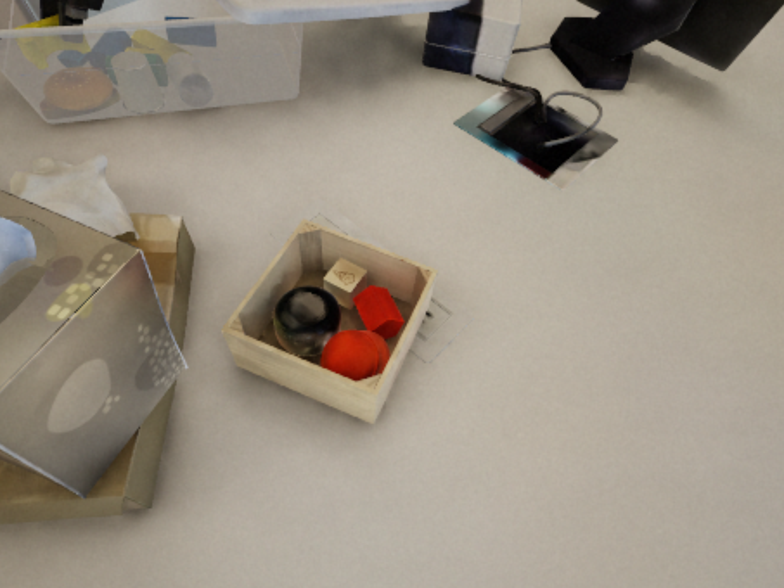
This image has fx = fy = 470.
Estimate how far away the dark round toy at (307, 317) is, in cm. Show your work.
Actual span ≈ 6.1 cm
Endpoints: (307, 285), (307, 356)
Span in pixels = 356 − 285 = 71 px
Distance from the camera = focal length × actual span ÷ span in pixels = 470 × 6.1 ÷ 71 = 40.4 cm
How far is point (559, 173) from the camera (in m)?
0.579
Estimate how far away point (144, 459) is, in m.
0.334
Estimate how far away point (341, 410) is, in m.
0.398
